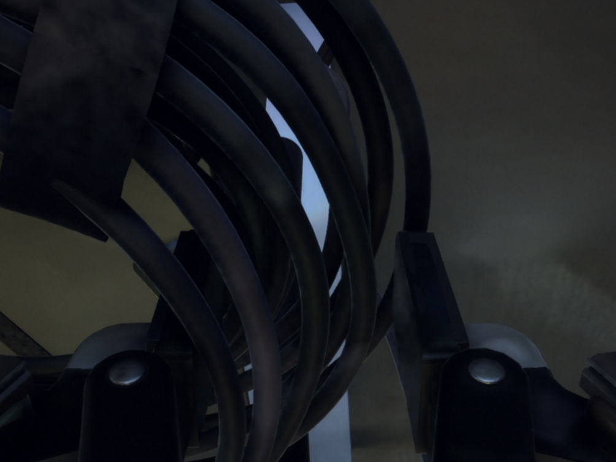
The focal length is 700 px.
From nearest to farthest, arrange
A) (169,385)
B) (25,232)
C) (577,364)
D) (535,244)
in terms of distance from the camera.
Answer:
(169,385) → (25,232) → (535,244) → (577,364)

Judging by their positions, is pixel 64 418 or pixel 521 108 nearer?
pixel 64 418

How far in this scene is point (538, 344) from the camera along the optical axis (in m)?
1.56

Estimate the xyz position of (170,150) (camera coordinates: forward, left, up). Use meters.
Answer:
(0.091, 0.018, 0.011)

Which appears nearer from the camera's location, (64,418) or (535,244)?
(64,418)

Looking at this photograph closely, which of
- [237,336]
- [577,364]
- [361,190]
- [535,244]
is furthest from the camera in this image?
[577,364]

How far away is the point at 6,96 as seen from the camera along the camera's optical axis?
0.11m

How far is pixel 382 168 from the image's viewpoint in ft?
0.43

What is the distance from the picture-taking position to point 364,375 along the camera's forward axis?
161.7 centimetres

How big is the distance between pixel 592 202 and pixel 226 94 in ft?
4.27

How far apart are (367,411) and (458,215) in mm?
634

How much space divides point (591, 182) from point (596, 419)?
1.27 metres

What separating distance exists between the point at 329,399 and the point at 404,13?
0.98m

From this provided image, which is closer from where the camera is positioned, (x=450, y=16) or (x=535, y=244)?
(x=450, y=16)

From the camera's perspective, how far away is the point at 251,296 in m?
0.10

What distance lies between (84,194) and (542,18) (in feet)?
3.57

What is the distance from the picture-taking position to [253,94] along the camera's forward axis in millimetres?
115

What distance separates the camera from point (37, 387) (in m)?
0.17

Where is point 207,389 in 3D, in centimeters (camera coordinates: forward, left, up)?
(11.8, 1.7, -2.7)

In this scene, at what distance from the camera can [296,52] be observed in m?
0.10

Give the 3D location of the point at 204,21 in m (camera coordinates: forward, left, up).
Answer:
(0.094, 0.014, 0.028)

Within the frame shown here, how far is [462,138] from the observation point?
1.20 meters

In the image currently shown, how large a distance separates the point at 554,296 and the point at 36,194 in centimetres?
148.0
